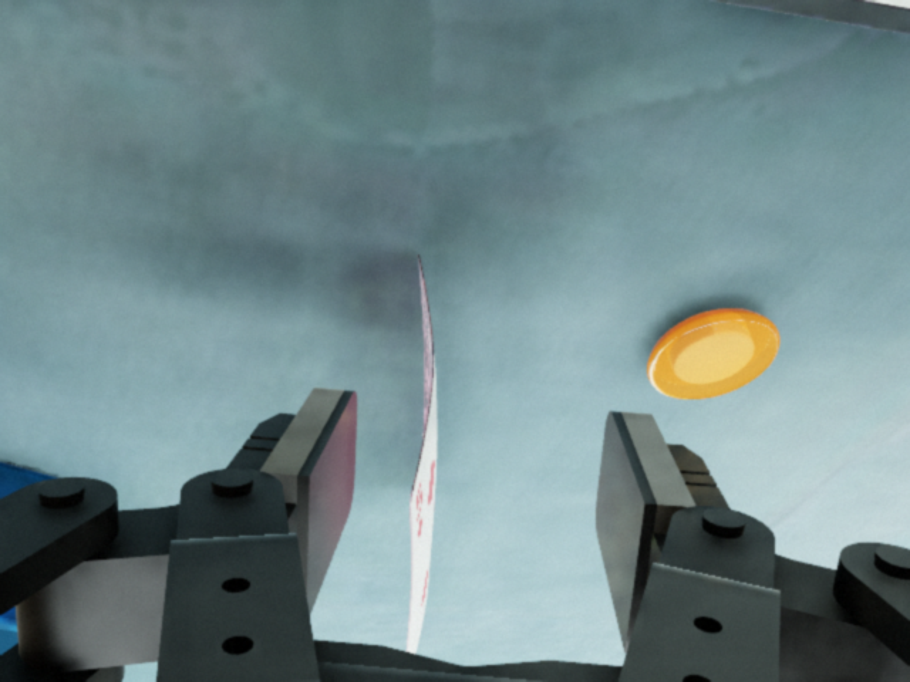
For a straight-on approach to the orange disc, shift the end effector 54 mm to the right and 1 mm up.
For a straight-on approach to the surface at column 745, row 147, shift the end effector 48 mm to the right and 49 mm up.
For a straight-on approach to the surface at column 713, row 185, shift the end effector 43 mm to the right and 42 mm up.
For a straight-on approach to the surface at column 434, row 34, shift the end effector 7 mm to the left and 68 mm up.
Counting only the direction the gripper points, the orange disc is ahead of the jaw tips by 59 mm.
The forward distance from the fingertips along the tool axis to the surface at column 745, row 147 is 34 mm.
Ignoring sideways offset, the surface at column 434, row 34 is ahead of the fingertips along the tool axis by 10 mm.
